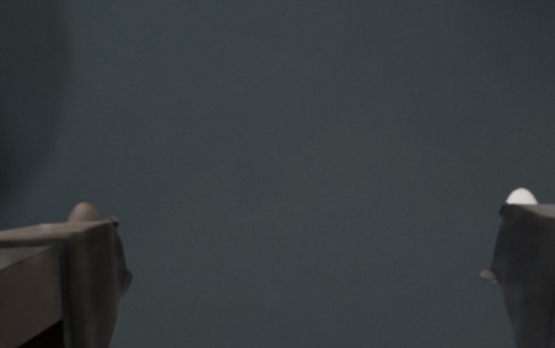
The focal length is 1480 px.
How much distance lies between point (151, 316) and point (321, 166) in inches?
2.34

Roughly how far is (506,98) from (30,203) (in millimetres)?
123

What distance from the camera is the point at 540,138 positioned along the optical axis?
14.63 inches

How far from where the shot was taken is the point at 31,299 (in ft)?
0.533

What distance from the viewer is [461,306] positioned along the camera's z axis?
385 millimetres

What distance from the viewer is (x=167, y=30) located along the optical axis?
36.3 cm

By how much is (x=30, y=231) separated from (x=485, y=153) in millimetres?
209

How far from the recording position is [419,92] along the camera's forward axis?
36.8cm

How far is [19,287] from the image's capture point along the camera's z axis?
0.517 feet

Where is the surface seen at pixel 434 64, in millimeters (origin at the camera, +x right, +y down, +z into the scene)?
(39, -27, 366)

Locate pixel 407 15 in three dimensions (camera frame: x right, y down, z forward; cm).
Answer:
(3.2, -3.9, 36.2)

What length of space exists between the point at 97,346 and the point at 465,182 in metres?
0.201

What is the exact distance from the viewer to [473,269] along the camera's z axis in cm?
38.2

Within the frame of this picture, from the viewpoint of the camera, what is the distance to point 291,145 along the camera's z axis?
14.65 inches

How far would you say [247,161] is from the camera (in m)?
0.373

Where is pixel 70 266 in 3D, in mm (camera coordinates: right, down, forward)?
(-24, 11, 175)
